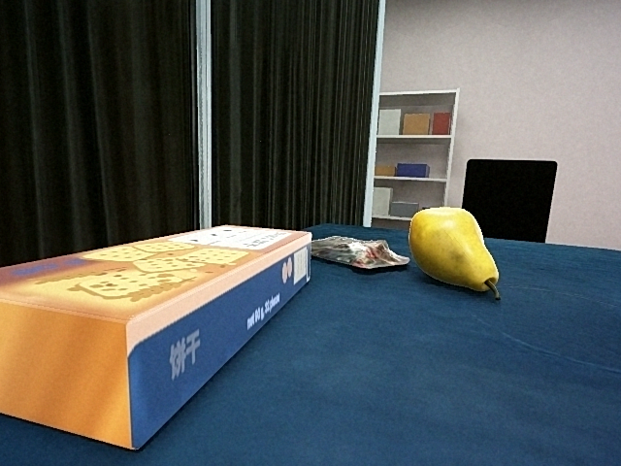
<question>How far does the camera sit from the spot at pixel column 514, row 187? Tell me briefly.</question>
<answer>145.4cm or so.</answer>
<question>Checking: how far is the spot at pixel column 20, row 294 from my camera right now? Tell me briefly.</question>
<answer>Maybe 11.5cm.</answer>
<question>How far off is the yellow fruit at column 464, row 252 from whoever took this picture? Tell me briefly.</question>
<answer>Around 27.0cm.</answer>
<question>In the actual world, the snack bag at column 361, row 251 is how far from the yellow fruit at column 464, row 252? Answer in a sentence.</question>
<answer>I get 11.5cm.</answer>
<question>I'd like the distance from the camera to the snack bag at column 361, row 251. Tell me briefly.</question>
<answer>Around 35.2cm.</answer>
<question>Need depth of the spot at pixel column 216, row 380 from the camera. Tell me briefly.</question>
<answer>Maybe 14.5cm.</answer>
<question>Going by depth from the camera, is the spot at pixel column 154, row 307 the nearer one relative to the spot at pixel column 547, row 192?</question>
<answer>yep</answer>
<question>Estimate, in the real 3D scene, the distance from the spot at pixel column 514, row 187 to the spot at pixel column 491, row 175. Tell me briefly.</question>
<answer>Looks like 12.4cm.</answer>
